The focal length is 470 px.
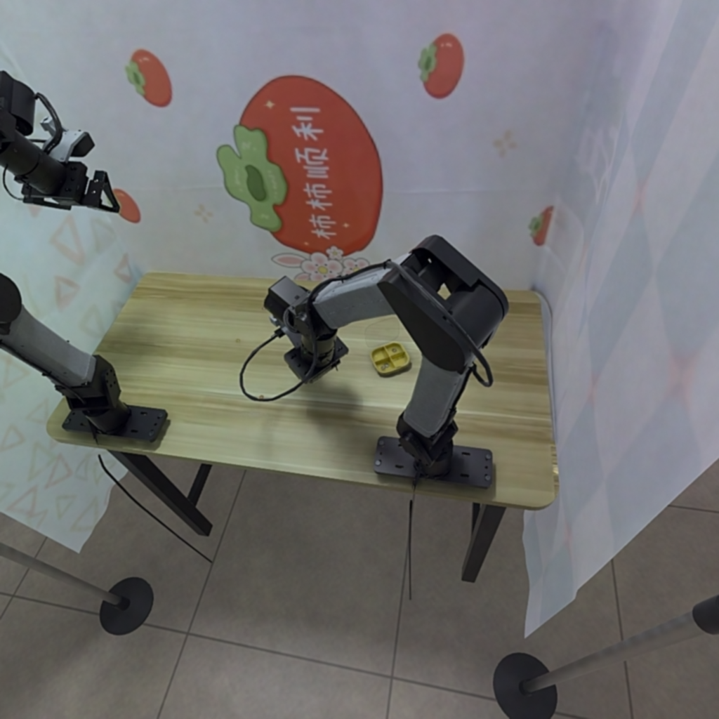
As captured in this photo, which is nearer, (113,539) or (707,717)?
(707,717)

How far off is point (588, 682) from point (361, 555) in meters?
0.678

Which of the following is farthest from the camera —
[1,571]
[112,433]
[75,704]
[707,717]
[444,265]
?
[1,571]

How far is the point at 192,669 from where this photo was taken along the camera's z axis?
1.325 metres

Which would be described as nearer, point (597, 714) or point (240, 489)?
point (597, 714)

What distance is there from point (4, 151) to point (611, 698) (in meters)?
1.717

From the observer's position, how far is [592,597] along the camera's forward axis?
1.350m

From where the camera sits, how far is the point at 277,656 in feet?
4.353

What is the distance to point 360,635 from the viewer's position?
134.1 centimetres

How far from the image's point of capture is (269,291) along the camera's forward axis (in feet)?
2.461

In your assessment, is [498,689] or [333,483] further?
[333,483]

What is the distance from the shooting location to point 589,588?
1.364 meters

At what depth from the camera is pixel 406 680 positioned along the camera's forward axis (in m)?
1.266

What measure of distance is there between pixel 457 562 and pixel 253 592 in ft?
2.053

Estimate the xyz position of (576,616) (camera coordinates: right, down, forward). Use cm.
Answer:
(60.6, 71.7, 132.5)

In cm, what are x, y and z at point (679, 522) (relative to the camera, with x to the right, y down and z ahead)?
(98.1, 50.1, 145.4)

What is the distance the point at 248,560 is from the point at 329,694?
0.438 m

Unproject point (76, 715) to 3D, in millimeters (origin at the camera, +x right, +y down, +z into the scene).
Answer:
(-766, 962, 1282)

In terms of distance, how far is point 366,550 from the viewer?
148.3 cm

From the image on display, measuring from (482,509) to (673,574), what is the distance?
0.808 meters

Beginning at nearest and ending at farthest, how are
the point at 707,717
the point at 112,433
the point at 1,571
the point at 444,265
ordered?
the point at 444,265 → the point at 112,433 → the point at 707,717 → the point at 1,571

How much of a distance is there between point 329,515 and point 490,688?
648 millimetres

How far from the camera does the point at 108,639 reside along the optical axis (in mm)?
1390
